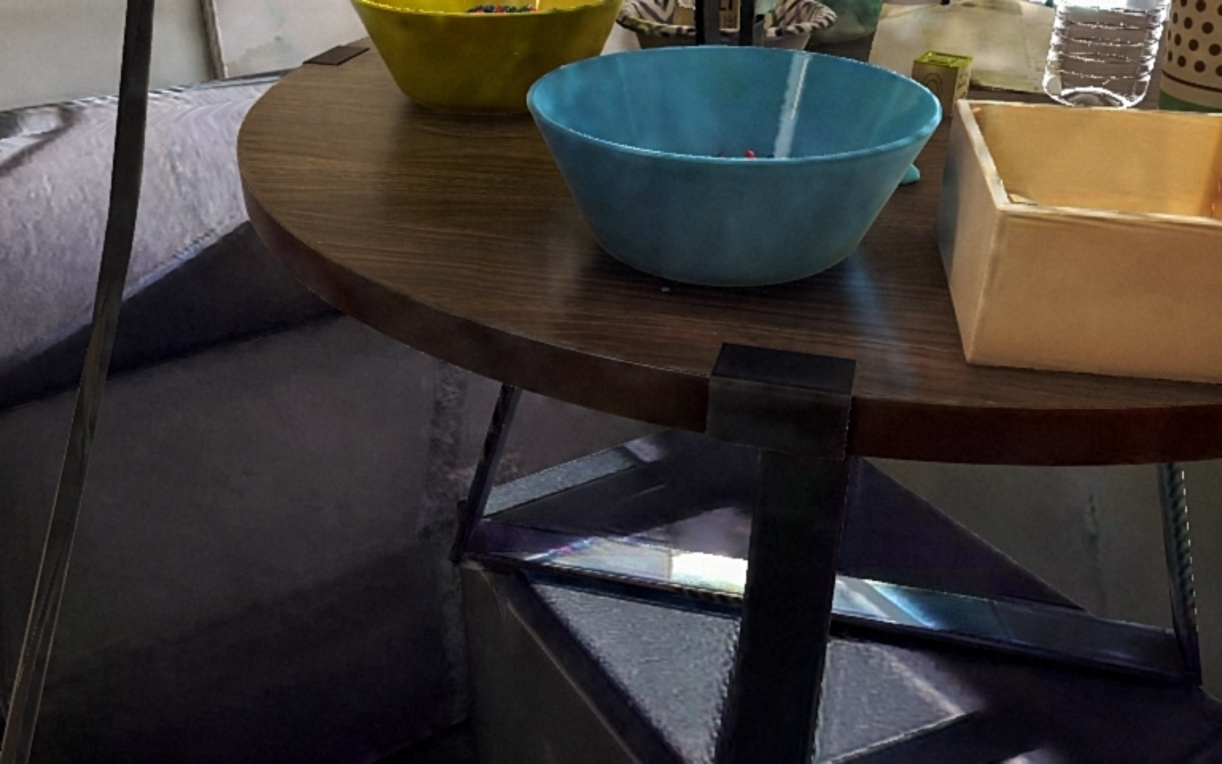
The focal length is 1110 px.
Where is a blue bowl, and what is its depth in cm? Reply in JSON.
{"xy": [799, 112], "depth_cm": 54.5}
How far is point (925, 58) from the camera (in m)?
0.687
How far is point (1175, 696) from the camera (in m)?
0.838
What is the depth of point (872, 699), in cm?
83.3
